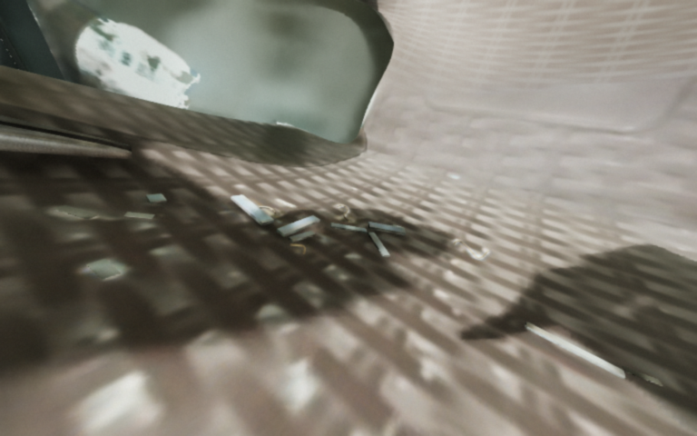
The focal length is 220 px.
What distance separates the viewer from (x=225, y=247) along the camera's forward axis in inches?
3.44

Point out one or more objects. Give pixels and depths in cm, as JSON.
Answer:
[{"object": "flat rectangular strip", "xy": [242, 203], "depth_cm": 11.4}, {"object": "thin white strip", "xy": [597, 361], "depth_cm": 7.0}]

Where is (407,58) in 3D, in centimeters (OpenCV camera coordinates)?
(6.7, -18.3, 24.8)

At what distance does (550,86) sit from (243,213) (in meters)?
0.260

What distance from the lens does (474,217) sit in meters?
0.168

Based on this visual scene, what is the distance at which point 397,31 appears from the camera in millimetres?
265

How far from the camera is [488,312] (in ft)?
0.289

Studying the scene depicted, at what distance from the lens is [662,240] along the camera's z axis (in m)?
0.137

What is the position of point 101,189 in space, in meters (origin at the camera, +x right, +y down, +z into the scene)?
(-0.103, -0.012, 0.091)

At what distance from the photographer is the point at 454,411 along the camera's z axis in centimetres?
5.3

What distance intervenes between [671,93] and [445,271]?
0.689 ft

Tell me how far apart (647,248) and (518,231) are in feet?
0.217

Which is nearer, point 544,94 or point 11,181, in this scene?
point 11,181

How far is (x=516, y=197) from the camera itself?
0.189 m

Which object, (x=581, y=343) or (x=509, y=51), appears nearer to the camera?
(x=581, y=343)

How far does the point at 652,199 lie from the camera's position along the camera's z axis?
15.3 cm

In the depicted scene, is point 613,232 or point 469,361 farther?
point 613,232

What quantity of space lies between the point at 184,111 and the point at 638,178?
355mm
